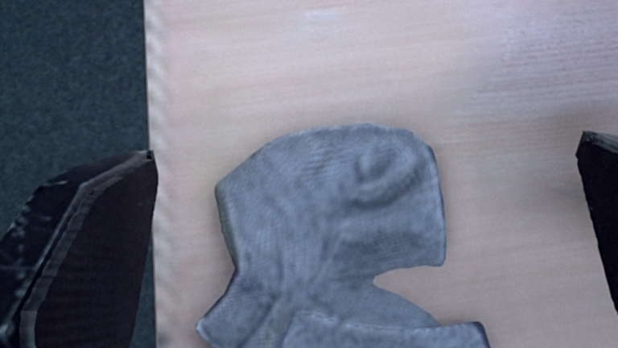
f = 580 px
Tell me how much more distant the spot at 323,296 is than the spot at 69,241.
0.103 m.
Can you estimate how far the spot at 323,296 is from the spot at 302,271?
0.010 m.
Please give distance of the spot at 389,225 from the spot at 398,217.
0.004 m.
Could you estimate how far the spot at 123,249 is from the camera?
0.087 m.
